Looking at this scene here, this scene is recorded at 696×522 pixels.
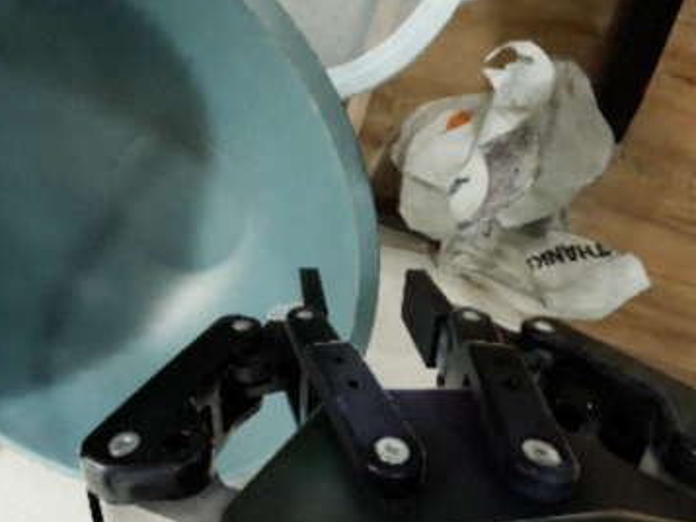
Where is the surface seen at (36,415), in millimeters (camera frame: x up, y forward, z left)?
(-103, 253, 208)

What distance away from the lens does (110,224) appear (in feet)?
1.023

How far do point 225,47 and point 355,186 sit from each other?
12.2cm

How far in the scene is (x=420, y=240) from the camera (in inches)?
42.02

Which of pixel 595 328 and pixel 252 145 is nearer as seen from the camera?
pixel 252 145

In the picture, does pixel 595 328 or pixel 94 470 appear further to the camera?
pixel 595 328

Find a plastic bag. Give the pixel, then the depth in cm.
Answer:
(453, 166), 67.5 cm

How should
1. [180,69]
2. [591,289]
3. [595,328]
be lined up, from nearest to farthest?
[180,69] < [591,289] < [595,328]

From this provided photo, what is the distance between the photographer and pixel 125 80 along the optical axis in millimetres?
263

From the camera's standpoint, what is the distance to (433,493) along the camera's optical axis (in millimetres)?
73

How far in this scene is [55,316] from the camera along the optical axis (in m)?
0.291

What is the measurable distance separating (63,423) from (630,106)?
3.432ft

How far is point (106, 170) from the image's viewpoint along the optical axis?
29.8 cm

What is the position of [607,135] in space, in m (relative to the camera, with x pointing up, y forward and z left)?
(0.195, 0.767, -0.395)

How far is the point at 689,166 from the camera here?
1092mm

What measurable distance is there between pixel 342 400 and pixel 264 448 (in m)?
0.163

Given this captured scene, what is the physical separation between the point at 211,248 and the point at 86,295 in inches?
4.10

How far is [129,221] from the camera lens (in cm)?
31.2
